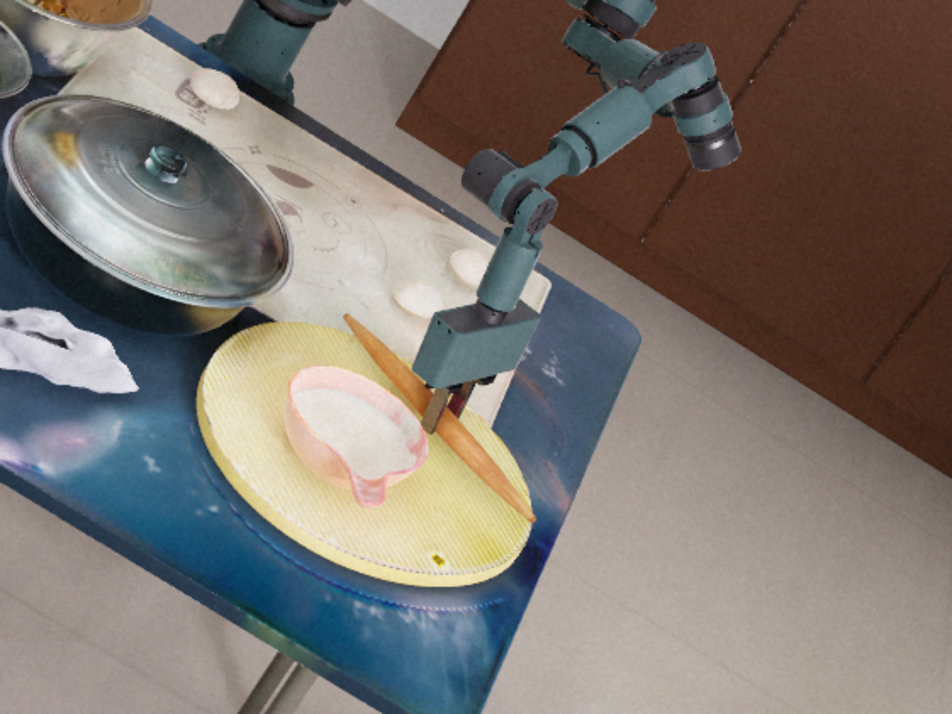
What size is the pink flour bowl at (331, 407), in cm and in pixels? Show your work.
Physical size ≈ 16.8 cm
Edges: (294, 374), (400, 480)
Apparent size = √((400 - 294)² + (480 - 374)²) = 150 px
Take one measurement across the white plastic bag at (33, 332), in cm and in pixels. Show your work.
Physical size ≈ 6.8 cm
Edges: (23, 370), (40, 308)
Apparent size = √((40 - 23)² + (370 - 308)²) = 64 px
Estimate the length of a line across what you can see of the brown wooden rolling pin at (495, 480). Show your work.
Physical size ≈ 16.1 cm
Edges: (440, 419), (533, 522)
Apparent size = √((533 - 440)² + (522 - 419)²) = 139 px
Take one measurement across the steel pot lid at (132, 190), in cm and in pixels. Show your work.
Physical size ≈ 33.5 cm
Edges: (10, 129), (286, 267)
Apparent size = √((286 - 10)² + (267 - 129)²) = 309 px
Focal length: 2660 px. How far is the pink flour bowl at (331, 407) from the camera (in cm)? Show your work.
Distance from the camera = focal length · physical size / apparent size = 2660 · 16.8 / 150 = 297.9 cm
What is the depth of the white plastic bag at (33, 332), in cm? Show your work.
Distance from the camera = focal length · physical size / apparent size = 2660 · 6.8 / 64 = 282.6 cm
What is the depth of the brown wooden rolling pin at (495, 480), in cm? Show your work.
Distance from the camera = focal length · physical size / apparent size = 2660 · 16.1 / 139 = 308.1 cm
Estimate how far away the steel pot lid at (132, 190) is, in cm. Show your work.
Distance from the camera = focal length · physical size / apparent size = 2660 · 33.5 / 309 = 288.4 cm
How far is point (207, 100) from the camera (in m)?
3.343
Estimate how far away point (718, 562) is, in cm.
473.4
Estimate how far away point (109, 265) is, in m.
2.801
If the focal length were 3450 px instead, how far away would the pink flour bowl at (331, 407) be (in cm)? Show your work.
Distance from the camera = focal length · physical size / apparent size = 3450 · 16.8 / 150 = 386.4 cm
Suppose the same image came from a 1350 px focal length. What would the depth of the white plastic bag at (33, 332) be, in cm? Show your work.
Distance from the camera = focal length · physical size / apparent size = 1350 · 6.8 / 64 = 143.4 cm
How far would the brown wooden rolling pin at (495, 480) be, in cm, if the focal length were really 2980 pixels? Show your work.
Distance from the camera = focal length · physical size / apparent size = 2980 · 16.1 / 139 = 345.2 cm
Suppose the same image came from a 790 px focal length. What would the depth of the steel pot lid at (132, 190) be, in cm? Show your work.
Distance from the camera = focal length · physical size / apparent size = 790 · 33.5 / 309 = 85.6 cm
